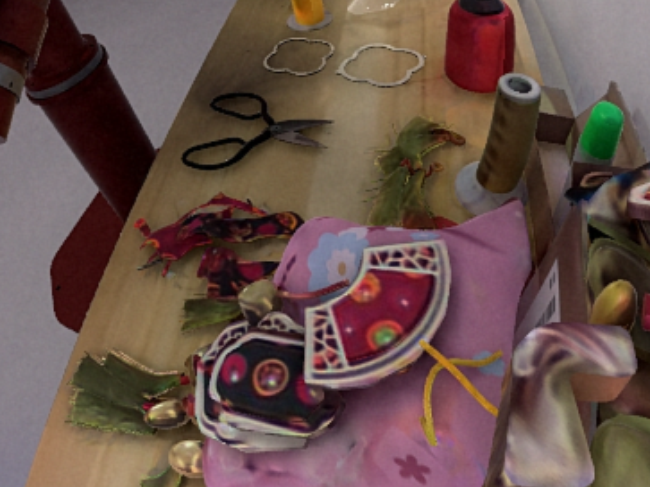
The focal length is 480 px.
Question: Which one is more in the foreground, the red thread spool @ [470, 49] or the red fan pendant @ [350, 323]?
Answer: the red fan pendant

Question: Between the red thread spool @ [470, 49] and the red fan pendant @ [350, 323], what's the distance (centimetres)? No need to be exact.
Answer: 32 centimeters

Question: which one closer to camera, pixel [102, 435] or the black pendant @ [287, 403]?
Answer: the black pendant @ [287, 403]

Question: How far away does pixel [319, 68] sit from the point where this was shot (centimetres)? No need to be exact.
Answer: 52 centimeters

